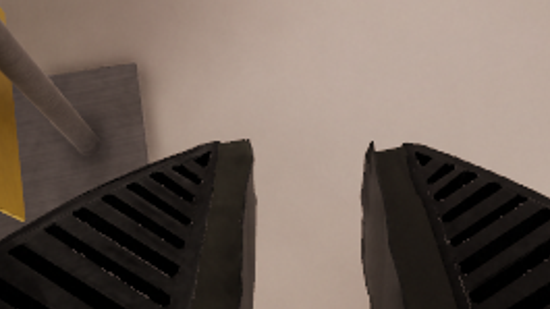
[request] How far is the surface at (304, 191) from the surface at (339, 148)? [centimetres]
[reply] 3 cm.
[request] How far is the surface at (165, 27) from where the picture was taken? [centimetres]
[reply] 38 cm.
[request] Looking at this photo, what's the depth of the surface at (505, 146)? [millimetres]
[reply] 367 mm.
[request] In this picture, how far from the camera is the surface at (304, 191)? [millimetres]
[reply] 358 mm.
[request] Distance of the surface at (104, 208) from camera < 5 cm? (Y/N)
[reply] N.
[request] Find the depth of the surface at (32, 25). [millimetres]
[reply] 381 mm.
